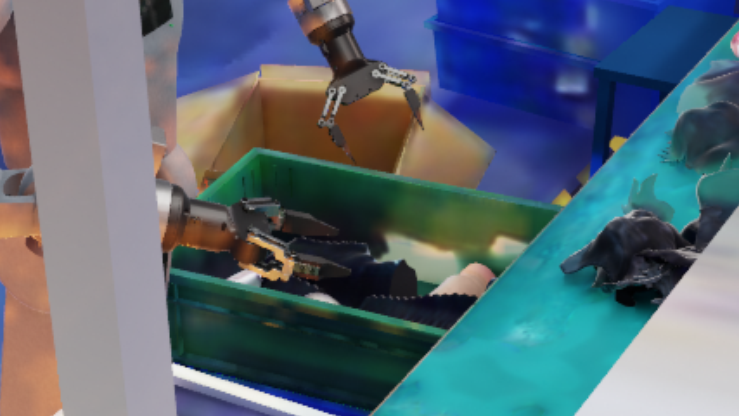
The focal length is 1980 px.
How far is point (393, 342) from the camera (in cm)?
282.8
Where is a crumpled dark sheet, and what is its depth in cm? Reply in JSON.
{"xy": [601, 278], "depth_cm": 237.3}
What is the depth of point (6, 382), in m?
2.522
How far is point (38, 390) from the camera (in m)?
2.495
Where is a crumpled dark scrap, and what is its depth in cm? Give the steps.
Pixel: (616, 259)
Edge pixels: (565, 273), (670, 223)
Size in the image = sqrt((670 - 565)^2 + (273 - 223)^2) = 116 px
Real size: about 13.9 cm
Depth = focal length * real size / size in the image = 1980 * 13.9 / 116 = 237.3 cm
